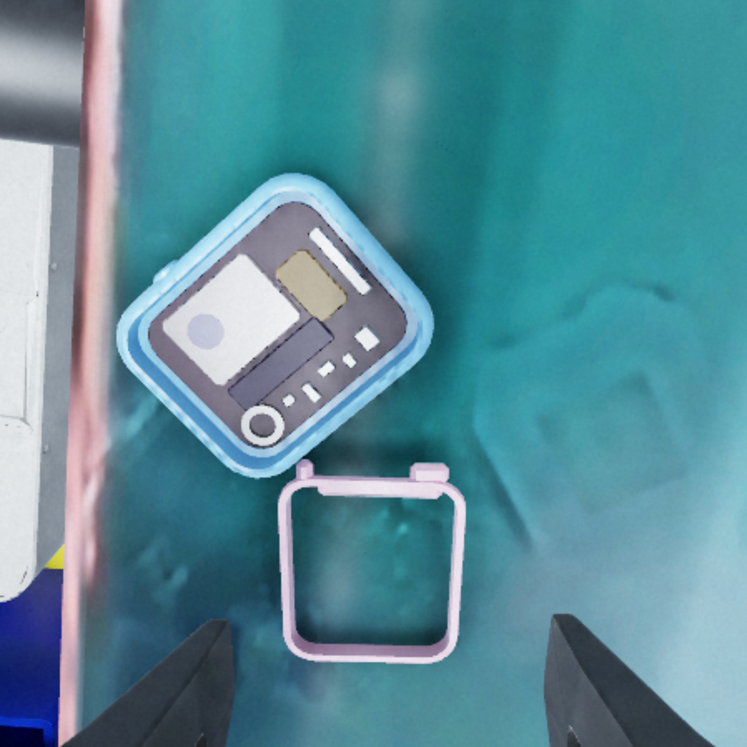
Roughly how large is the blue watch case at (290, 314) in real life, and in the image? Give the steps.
Real span ≈ 4.6 cm
Endpoints: (173, 414), (377, 241)
Apparent span = √((377 - 173)² + (414 - 241)²) = 267 px
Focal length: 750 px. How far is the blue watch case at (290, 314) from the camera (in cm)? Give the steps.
Depth = focal length × real span / apparent span = 750 × 4.6 / 267 = 12.9 cm
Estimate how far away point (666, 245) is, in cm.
13.2
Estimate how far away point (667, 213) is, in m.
0.131
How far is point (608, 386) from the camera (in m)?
0.139
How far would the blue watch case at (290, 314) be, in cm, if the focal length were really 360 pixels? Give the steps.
Depth = focal length × real span / apparent span = 360 × 4.6 / 267 = 6.2 cm
